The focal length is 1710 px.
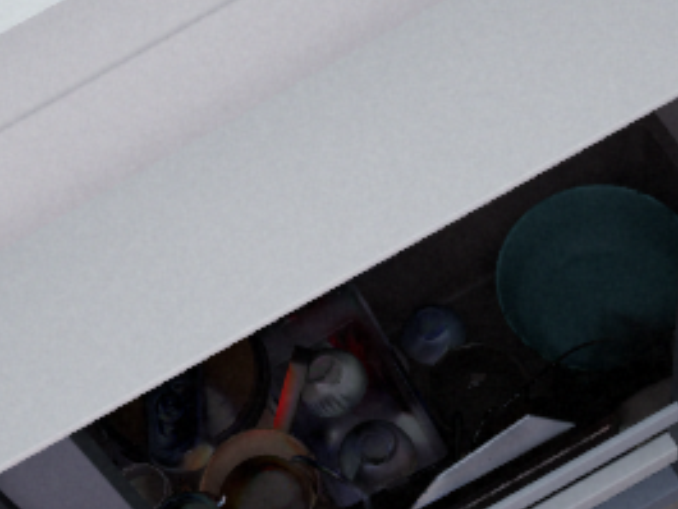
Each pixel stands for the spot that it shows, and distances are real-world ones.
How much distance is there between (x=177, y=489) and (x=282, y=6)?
1.168 metres

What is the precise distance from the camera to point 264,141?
1.274 m

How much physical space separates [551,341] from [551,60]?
65.36 inches

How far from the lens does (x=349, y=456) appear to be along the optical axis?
2.699 metres

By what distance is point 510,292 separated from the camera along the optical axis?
2.871 metres

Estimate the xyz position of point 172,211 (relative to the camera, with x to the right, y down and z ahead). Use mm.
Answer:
(-123, -32, 1261)

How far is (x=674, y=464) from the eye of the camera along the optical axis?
2237 mm

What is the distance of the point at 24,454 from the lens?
119.7cm

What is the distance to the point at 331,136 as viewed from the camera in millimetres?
1268

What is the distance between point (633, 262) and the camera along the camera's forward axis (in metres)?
2.930

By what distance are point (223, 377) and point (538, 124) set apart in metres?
1.498

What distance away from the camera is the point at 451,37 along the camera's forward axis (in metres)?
1.289

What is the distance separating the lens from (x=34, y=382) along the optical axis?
1.218m

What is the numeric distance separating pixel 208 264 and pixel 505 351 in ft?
5.288

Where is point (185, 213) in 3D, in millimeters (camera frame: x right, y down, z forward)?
(-114, -30, 1258)

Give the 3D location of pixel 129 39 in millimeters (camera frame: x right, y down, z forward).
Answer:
(-141, -145, 1143)
